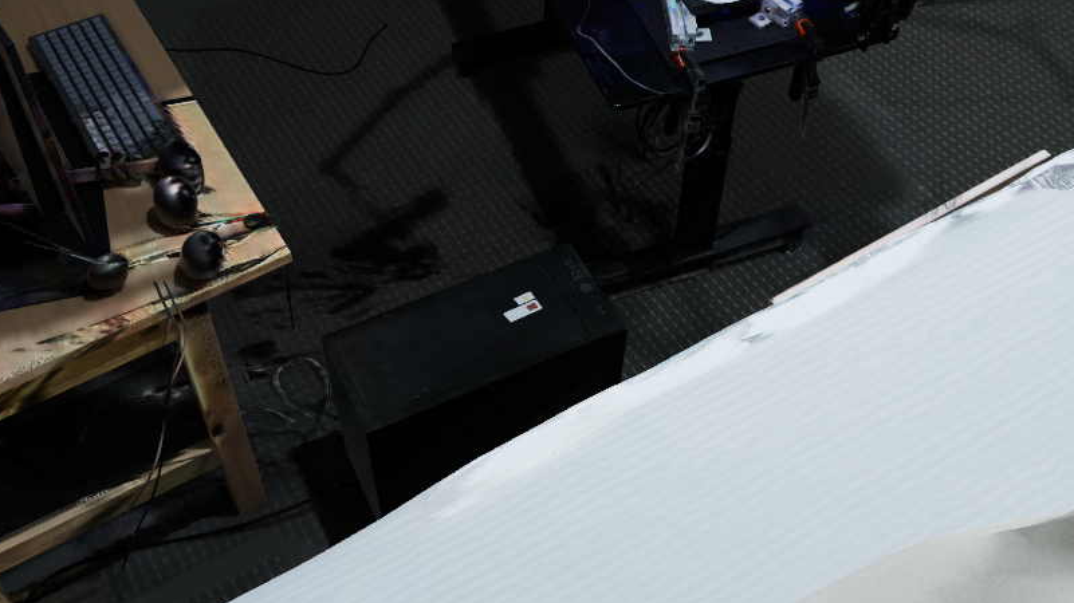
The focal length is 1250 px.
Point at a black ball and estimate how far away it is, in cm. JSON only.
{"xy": [176, 173], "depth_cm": 216.0}
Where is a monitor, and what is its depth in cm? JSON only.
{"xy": [2, 79], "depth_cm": 178.1}
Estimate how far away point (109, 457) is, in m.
2.76
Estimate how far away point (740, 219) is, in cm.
309.0
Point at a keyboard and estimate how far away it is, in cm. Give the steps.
Pixel: (118, 110)
Edges: (67, 113), (138, 69)
Apparent size = √((138 − 67)² + (113 − 69)²) = 84 px
Real size ≈ 16.7 cm
Depth = focal length × real size / apparent size = 1250 × 16.7 / 84 = 248.5 cm
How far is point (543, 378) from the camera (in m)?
2.36
